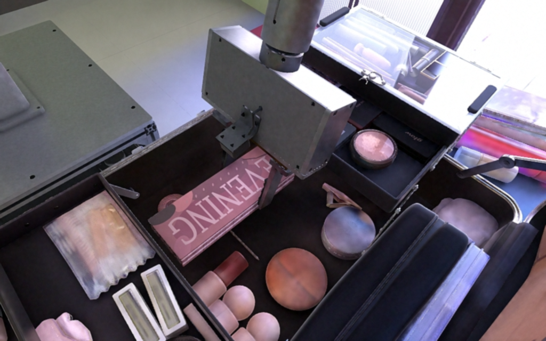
1. Looking at this photo, what's the depth of the pink lettered palette at [191, 213] (m)? Tell me briefly.
It's roughly 0.399 metres from the lens.
2. Distance of the small white box at [133, 299] from the lens (m)? Tell me briefly.
Depth: 0.311 metres.
3. The round compact at [341, 227] is how far from the camera (m)? Tell me briefly.
0.467 metres.
